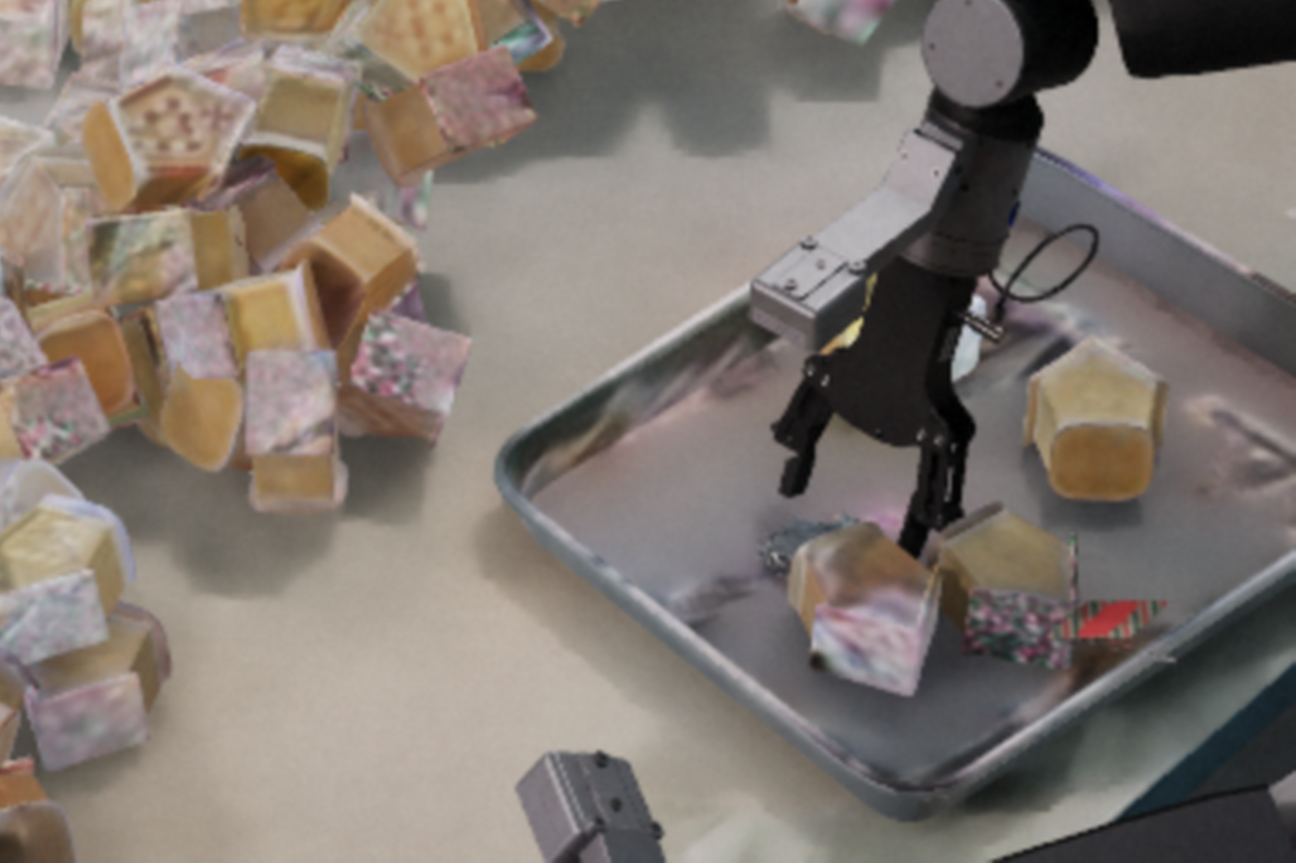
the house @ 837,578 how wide About 0.08 m
